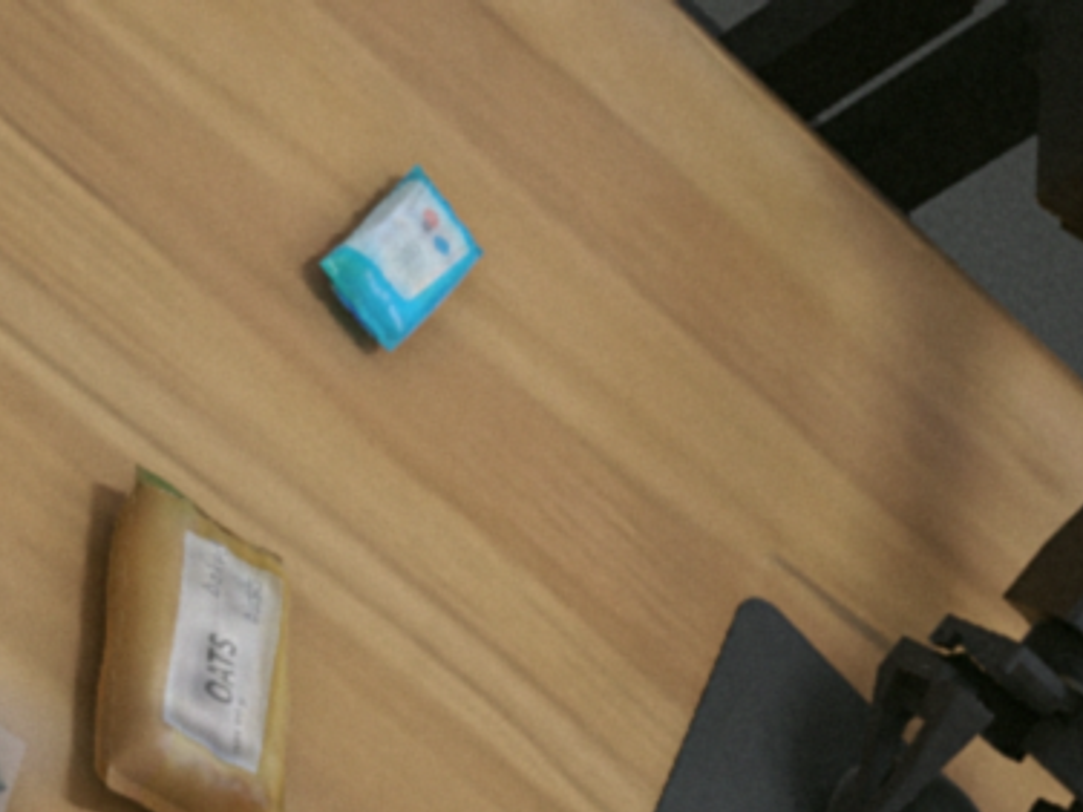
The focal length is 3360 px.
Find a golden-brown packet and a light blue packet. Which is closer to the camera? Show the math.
Golden-brown packet: pixel (174, 727), depth ≈ 110.2 cm
Light blue packet: pixel (378, 283), depth ≈ 129.1 cm
Comparison: 110.2 < 129.1
Answer: golden-brown packet
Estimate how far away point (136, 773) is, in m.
1.10
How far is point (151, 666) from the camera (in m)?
1.11
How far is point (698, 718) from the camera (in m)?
1.34
